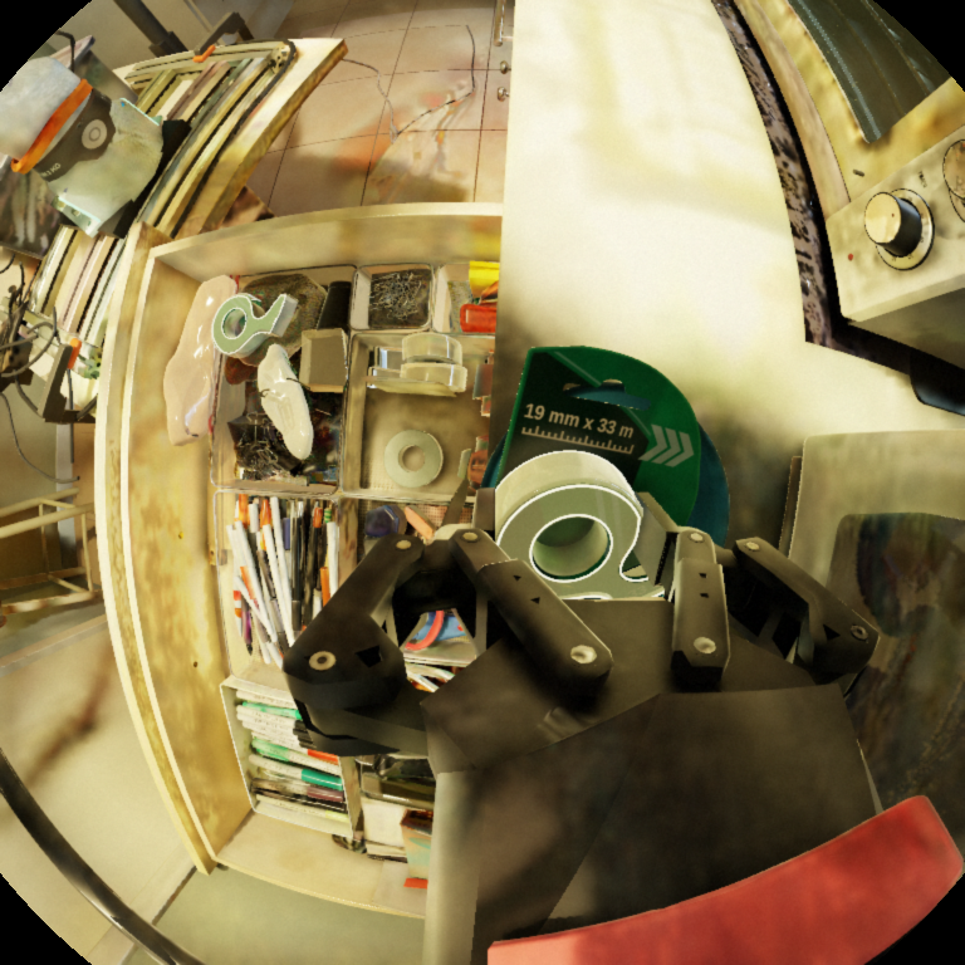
Judging by the wrist camera, the tool tip reaches alignment with the pinkish plastic pouch @ (200, 370) by moving up.
In the gripper's forward direction, the gap from the tips to the pinkish plastic pouch @ (200, 370) measures 8.5 inches.
Compared with the fingertips, the pinkish plastic pouch @ (200, 370) sits off to the side by 12.7 inches left.
